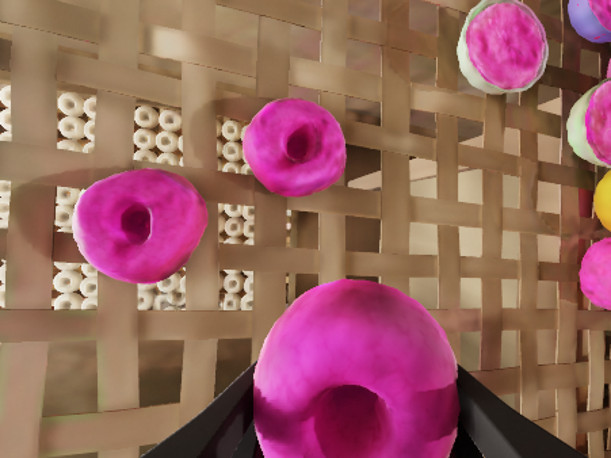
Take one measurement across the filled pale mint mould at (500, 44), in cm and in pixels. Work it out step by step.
True size ~ 6.4 cm
Edge pixels: (456, 51), (545, 38)
Apparent size = sqrt((545 - 456)**2 + (51 - 38)**2) = 90 px
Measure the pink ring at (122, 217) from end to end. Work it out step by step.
True size ~ 5.7 cm
Edge pixels: (139, 169), (139, 282)
Apparent size = 282 - 169 = 113 px
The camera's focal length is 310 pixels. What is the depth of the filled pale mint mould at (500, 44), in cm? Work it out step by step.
Depth = focal length * true size / apparent size = 310 * 6.4 / 90 = 22.0 cm
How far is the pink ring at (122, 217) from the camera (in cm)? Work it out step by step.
Depth = focal length * true size / apparent size = 310 * 5.7 / 113 = 15.6 cm
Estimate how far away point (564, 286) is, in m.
0.252
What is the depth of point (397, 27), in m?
0.216
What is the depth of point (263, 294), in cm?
18.9
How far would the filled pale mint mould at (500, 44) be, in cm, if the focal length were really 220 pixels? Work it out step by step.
Depth = focal length * true size / apparent size = 220 * 6.4 / 90 = 15.6 cm
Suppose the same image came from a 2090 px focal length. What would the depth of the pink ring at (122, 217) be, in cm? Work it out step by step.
Depth = focal length * true size / apparent size = 2090 * 5.7 / 113 = 105.4 cm
